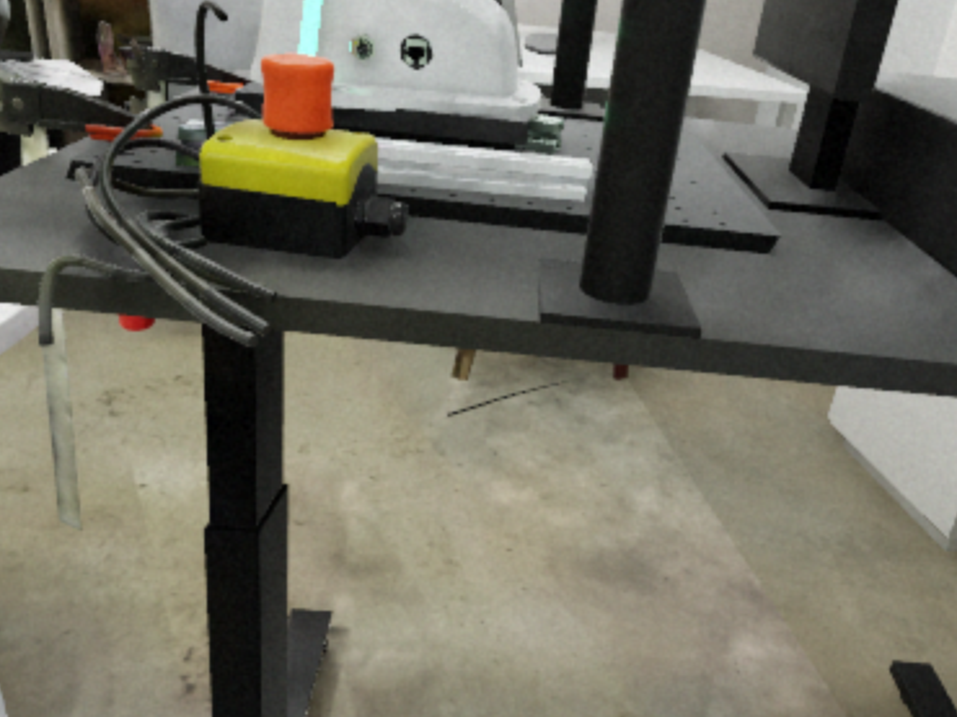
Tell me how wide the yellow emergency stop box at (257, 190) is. The yellow emergency stop box at (257, 190): about 6.6 centimeters.
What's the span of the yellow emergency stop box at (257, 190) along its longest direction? It's 10.8 centimeters long.
